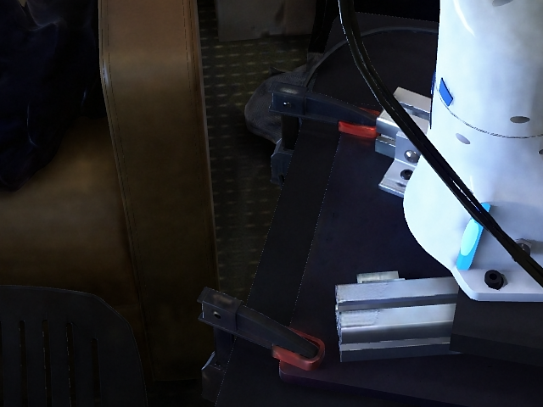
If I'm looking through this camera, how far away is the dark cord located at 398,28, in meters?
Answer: About 1.23 m.
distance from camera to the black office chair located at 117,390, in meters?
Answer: Depth: 1.33 m.
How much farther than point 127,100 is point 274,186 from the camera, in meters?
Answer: Depth difference is 0.79 m.
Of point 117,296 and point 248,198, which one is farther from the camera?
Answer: Point 248,198 sits farther back.
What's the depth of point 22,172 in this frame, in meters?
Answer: About 1.49 m from the camera.
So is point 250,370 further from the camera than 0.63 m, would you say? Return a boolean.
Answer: True
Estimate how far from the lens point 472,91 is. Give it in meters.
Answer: Somewhere near 0.87 m.
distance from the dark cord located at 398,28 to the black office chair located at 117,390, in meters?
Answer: approx 0.47 m
